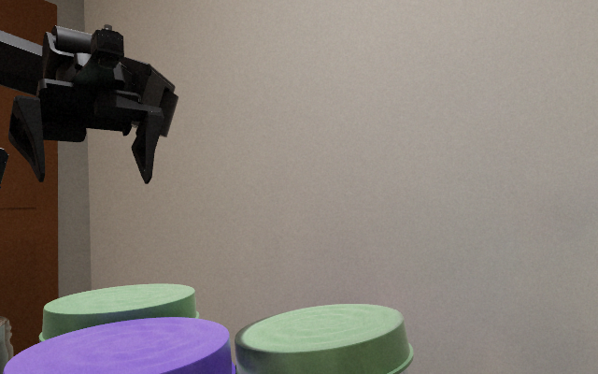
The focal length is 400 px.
<question>Please give distance of the surface at (131, 338) from the surface at (105, 76). Give it in millimeters.</question>
<answer>They're about 336 millimeters apart.</answer>
<question>Please give distance of the surface at (330, 365) from the surface at (104, 340). Give it in millimeters.</question>
<answer>They're about 107 millimeters apart.</answer>
<question>Please give distance of the surface at (244, 373) from the surface at (217, 343). Give it in millimeters.</question>
<answer>They're about 28 millimeters apart.</answer>
